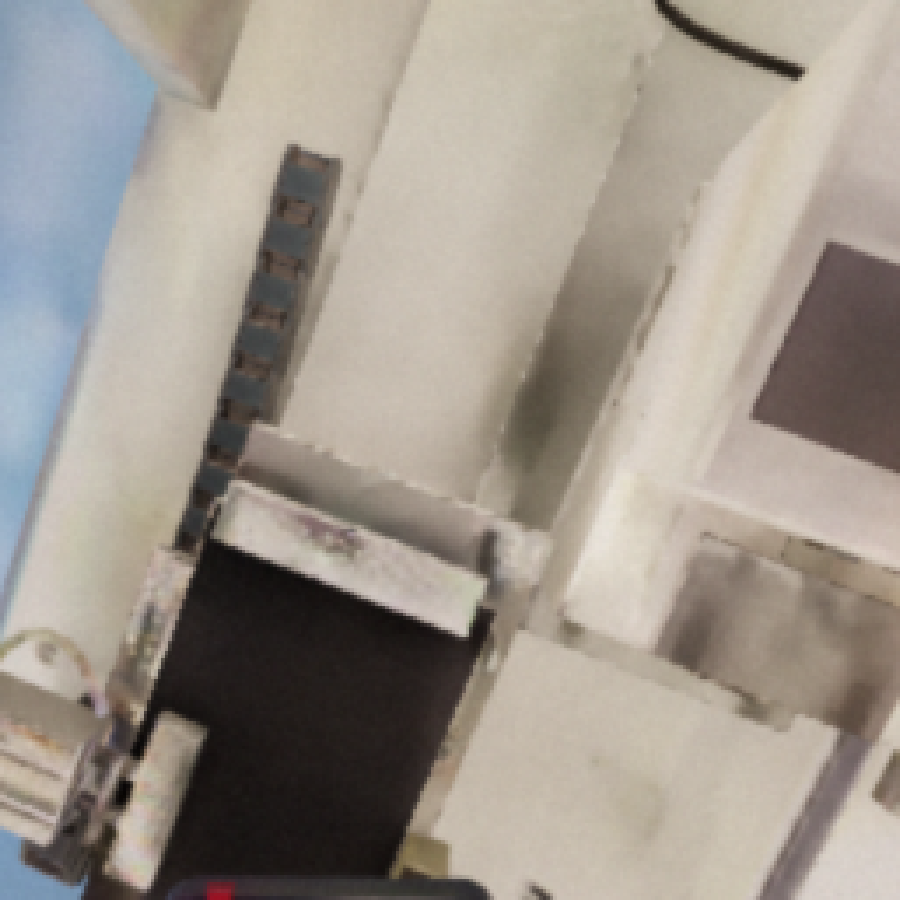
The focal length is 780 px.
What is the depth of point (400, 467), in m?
0.325
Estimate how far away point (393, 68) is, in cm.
32.4
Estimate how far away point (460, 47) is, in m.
0.303
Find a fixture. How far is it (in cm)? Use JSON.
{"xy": [341, 723], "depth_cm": 26.5}
